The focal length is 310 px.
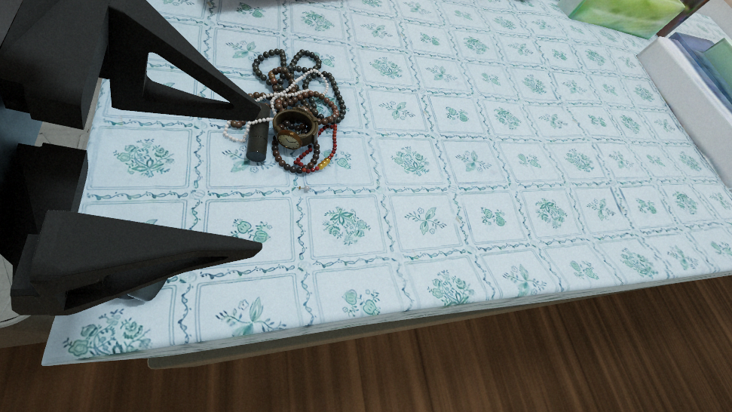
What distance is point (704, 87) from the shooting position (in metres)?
0.617

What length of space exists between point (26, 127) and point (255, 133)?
212 mm

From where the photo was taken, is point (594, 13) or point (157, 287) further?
point (594, 13)

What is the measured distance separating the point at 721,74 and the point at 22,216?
43.36 inches

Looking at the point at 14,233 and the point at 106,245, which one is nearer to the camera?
the point at 106,245

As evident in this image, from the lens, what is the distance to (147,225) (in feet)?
0.364

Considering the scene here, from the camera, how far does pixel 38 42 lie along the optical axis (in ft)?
0.365

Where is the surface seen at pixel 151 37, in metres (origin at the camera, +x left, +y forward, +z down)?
(0.101, 0.145, -0.079)

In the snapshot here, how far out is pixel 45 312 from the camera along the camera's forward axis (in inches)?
4.83

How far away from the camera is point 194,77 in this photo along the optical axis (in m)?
0.166

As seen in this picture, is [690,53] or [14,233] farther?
[690,53]

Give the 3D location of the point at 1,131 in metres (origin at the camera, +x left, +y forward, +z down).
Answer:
(0.134, 0.114, -0.027)

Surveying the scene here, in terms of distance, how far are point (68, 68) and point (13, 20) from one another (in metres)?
0.021

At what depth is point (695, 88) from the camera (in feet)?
2.040

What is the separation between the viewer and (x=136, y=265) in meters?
0.108

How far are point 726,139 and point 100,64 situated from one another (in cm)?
92.7

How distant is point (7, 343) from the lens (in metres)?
0.496
